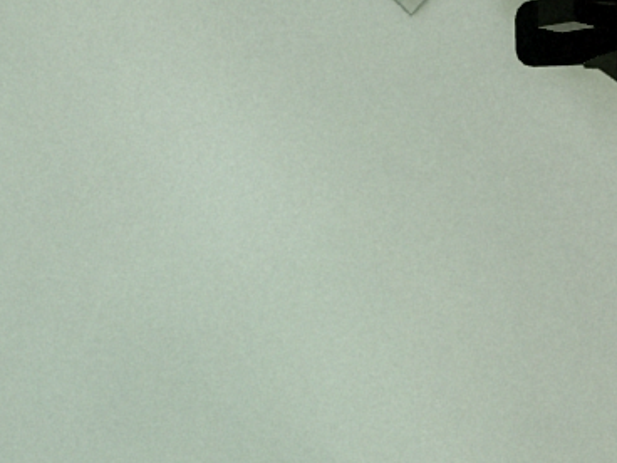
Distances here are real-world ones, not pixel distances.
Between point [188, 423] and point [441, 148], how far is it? 11.2 inches
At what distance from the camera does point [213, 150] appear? 29.4 inches
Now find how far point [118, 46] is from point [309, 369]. 11.5 inches
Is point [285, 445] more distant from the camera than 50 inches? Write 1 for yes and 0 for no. 0
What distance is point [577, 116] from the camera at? 27.8 inches
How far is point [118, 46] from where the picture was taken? 29.8 inches
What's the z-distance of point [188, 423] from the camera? 29.6 inches
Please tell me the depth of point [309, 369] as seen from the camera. 29.0 inches
